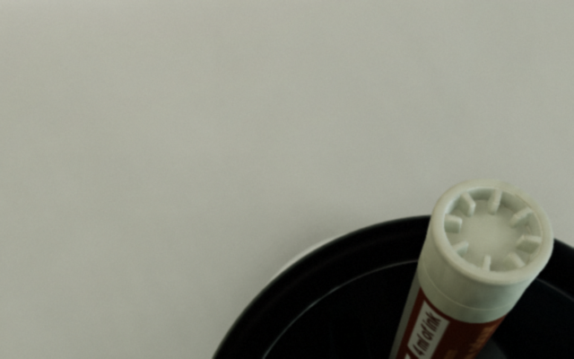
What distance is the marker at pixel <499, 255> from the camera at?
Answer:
approximately 107 millimeters
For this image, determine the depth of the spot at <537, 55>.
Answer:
approximately 228 millimeters
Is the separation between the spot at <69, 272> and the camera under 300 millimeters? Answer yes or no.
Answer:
yes
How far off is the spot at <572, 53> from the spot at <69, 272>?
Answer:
approximately 188 millimeters
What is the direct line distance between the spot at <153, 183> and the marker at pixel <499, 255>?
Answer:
approximately 142 millimeters
